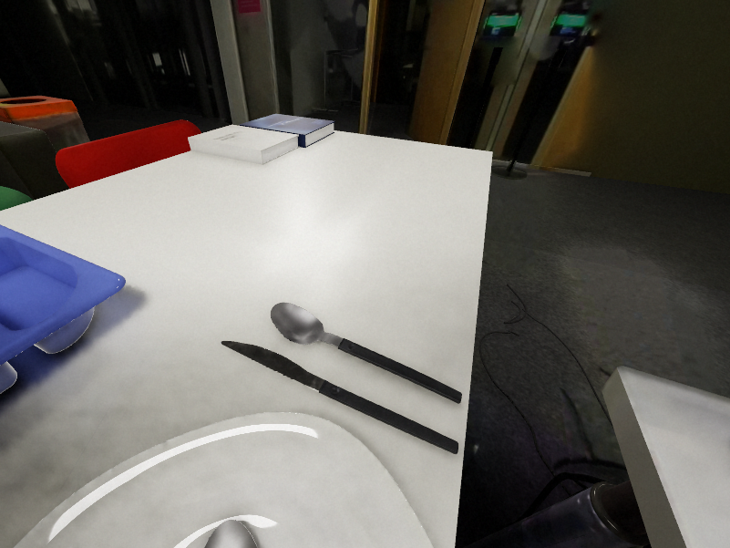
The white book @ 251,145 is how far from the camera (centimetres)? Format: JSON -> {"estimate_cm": 66.3}
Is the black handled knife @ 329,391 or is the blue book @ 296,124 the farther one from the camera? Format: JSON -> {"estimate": "blue book"}
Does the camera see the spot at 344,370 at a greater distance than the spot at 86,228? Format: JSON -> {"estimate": false}
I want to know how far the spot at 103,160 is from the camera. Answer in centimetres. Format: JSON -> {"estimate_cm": 65.5}
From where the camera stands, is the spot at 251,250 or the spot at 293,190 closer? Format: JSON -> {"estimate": "spot at 251,250"}
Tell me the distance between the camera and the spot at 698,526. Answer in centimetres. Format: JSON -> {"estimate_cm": 17.9}
